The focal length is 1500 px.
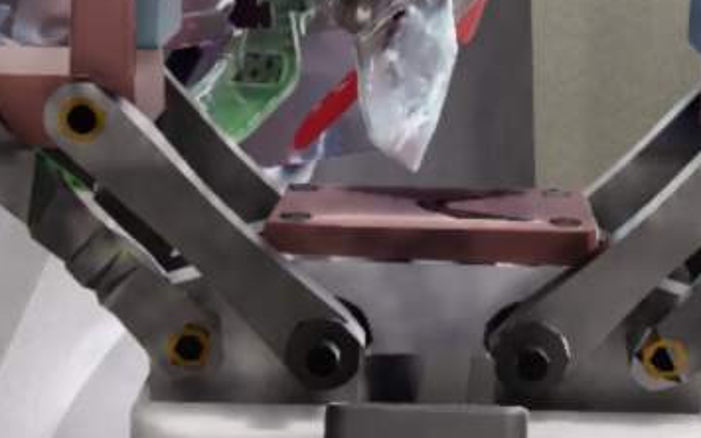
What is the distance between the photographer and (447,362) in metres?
0.179

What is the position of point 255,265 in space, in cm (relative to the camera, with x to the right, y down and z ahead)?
(-1.3, 0.6, 20.3)

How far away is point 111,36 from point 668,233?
3.10 inches

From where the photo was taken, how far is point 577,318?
203 mm

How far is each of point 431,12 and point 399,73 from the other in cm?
3.6

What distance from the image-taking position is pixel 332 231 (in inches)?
8.13

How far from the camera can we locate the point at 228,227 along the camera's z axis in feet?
0.664

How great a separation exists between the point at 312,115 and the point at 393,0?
135 millimetres

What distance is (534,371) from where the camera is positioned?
0.202 metres

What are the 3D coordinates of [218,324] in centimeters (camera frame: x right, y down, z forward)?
(-1.8, 1.5, 20.8)

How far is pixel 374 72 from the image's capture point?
2.410ft

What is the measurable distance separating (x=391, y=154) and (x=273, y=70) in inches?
29.48

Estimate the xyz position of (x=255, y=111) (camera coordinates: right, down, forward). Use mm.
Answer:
(-90, -102, 1428)

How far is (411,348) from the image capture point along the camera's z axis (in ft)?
0.691

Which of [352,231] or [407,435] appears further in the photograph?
[352,231]

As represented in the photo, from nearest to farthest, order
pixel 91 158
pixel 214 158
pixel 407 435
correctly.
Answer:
1. pixel 407 435
2. pixel 91 158
3. pixel 214 158

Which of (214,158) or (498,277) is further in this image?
(214,158)

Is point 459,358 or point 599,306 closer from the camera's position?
point 459,358

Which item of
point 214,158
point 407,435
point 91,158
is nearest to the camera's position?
point 407,435

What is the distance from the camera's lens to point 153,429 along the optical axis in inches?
8.20

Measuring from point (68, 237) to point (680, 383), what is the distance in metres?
0.086

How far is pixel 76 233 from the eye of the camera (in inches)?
8.10
